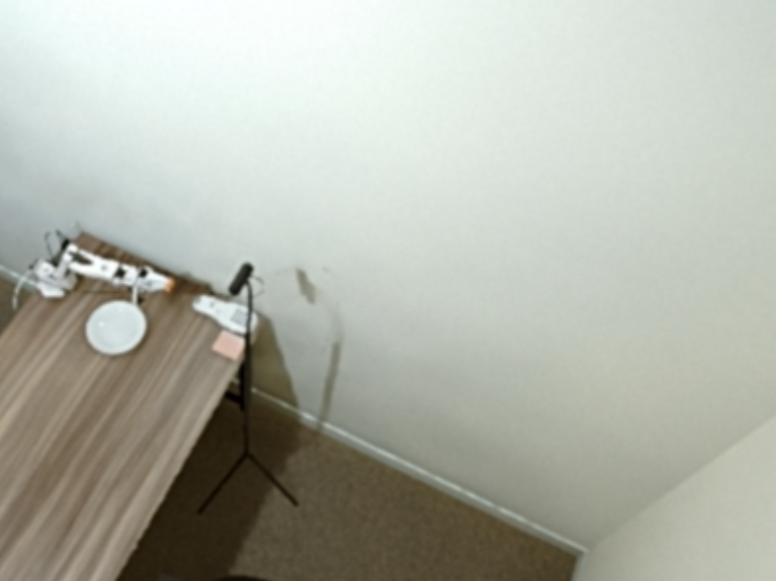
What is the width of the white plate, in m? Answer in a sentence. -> I'd put it at 0.17 m.
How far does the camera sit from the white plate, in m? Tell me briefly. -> Somewhere near 2.57 m.
